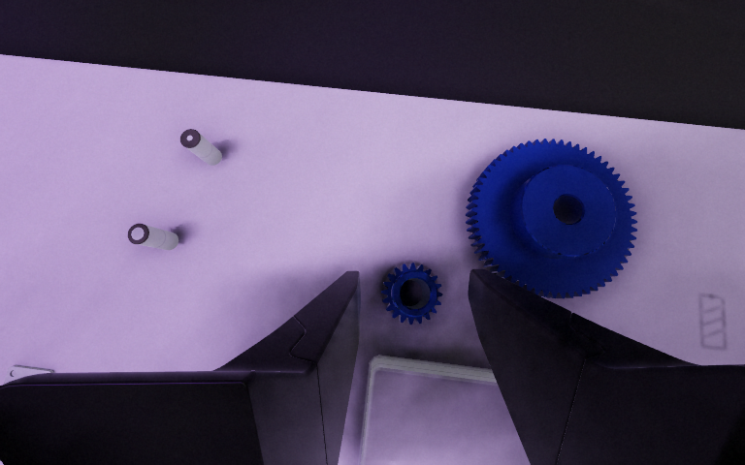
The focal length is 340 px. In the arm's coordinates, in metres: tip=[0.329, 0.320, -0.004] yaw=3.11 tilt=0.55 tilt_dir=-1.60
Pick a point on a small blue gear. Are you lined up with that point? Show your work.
Small blue gear: at (415, 273)
Where the gripper would land: (407, 286)
Error right in the image ≈ 0.001 m
Error up in the image ≈ 0.004 m
Image right, in the arm's axes = (cos(yaw), sin(yaw)) = (cos(3.11), sin(3.11)) = (-1.000, 0.032)
Image up, in the arm's axes = (-sin(yaw), cos(yaw)) = (-0.032, -1.000)
Move = error right × image right + error up × image up = 0.001 × (-1.000, 0.032) + 0.004 × (-0.032, -1.000) = (-0.001, -0.004) m
New position = tip + move = (0.329, 0.320) + (-0.001, -0.004) = (0.328, 0.316) m
Distance to move = √((-0.001)² + (-0.004)²) = 0.004 m
Lined up (within 0.02 m)? 0.004 < 0.02, so yes
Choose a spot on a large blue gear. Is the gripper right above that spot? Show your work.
Large blue gear: at (532, 220)
Where the gripper would land: (407, 286)
Error right in the image ≈ 0.042 m
Error up in the image ≈ 0.021 m
Image right, in the arm's axes = (cos(yaw), sin(yaw)) = (cos(3.11), sin(3.11)) = (-1.000, 0.032)
Image up, in the arm's axes = (-sin(yaw), cos(yaw)) = (-0.032, -1.000)
Move = error right × image right + error up × image up = 0.042 × (-1.000, 0.032) + 0.021 × (-0.032, -1.000) = (-0.043, -0.020) m
New position = tip + move = (0.329, 0.320) + (-0.043, -0.020) = (0.286, 0.300) m
Distance to move = √((-0.043)² + (-0.020)²) = 0.047 m
Lined up (within 0.02 m)? 0.047 ≥ 0.02, so no
